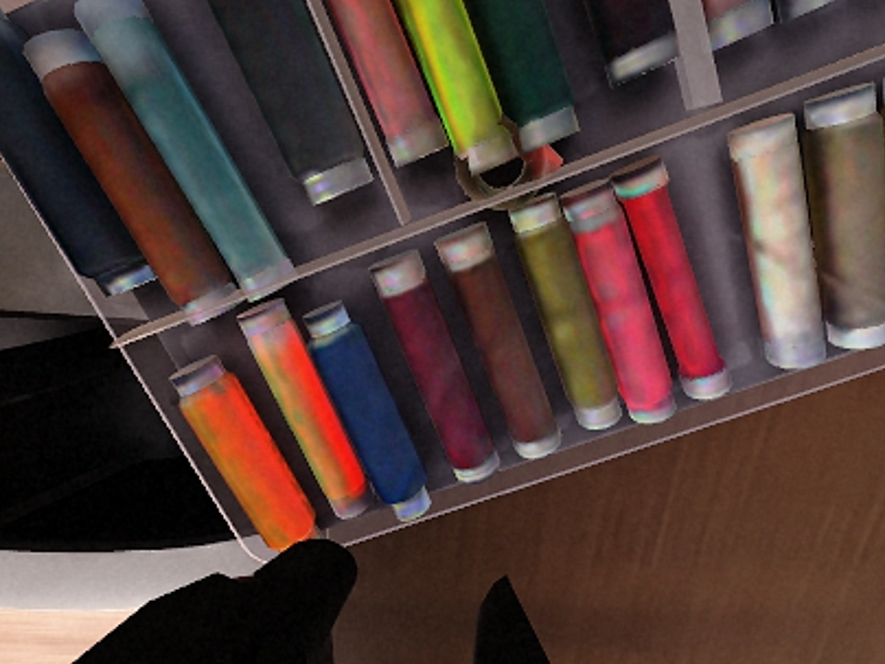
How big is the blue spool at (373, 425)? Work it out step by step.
Real size ≈ 6.3 cm
Edges: (321, 306), (415, 519)
Size in pixels = √((415 - 321)² + (519 - 306)²) = 233 px
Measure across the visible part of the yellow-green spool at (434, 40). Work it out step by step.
Real size ≈ 1.3 cm
Edges: (414, 49), (470, 27)
Size in pixels = √((470 - 414)² + (49 - 27)²) = 60 px
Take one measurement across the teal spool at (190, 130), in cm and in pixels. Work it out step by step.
Real size ≈ 1.3 cm
Edges: (158, 151), (210, 119)
Size in pixels = √((210 - 158)² + (151 - 119)²) = 61 px
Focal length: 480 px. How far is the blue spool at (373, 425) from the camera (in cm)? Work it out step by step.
Depth = focal length · real size / size in pixels = 480 · 6.3 / 233 = 13.0 cm
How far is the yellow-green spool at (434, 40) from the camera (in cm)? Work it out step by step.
Depth = focal length · real size / size in pixels = 480 · 1.3 / 60 = 10.4 cm
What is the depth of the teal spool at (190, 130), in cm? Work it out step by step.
Depth = focal length · real size / size in pixels = 480 · 1.3 / 61 = 10.2 cm
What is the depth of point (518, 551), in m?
0.187
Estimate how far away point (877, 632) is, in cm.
20.4
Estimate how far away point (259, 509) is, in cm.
12.8
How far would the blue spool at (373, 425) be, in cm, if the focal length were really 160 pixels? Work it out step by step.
Depth = focal length · real size / size in pixels = 160 · 6.3 / 233 = 4.3 cm
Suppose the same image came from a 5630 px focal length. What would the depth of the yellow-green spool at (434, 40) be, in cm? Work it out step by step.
Depth = focal length · real size / size in pixels = 5630 · 1.3 / 60 = 122.0 cm
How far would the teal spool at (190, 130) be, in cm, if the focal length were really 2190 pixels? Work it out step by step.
Depth = focal length · real size / size in pixels = 2190 · 1.3 / 61 = 46.7 cm
